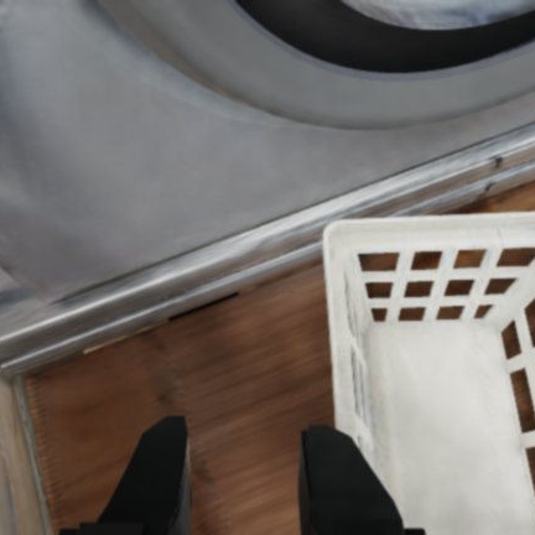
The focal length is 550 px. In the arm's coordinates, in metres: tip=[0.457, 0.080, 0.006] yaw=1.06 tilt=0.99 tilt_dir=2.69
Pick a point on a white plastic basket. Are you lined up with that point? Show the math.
White plastic basket: pixel (461, 484)
Where the gripper would land, going straight down: (263, 467)
Gap right in the image ≈ 0.080 m
Gap up in the image ≈ -0.007 m
Image right, in the arm's axes = (cos(yaw), sin(yaw)) = (cos(1.06), sin(1.06)) = (0.489, 0.872)
Image up, in the arm's axes = (-sin(yaw), cos(yaw)) = (-0.872, 0.489)
Move = gap right × image right + gap up × image up = 0.080 × (0.489, 0.872) + (-0.007) × (-0.872, 0.489) = (0.045, 0.066) m
Goal = tip + move = (0.457, 0.080) + (0.045, 0.066) = (0.502, 0.146) m
Length of the move = √(0.045² + 0.066²) = 0.080 m
Lined up (within 0.02 m)? 0.080 ≥ 0.02, so no
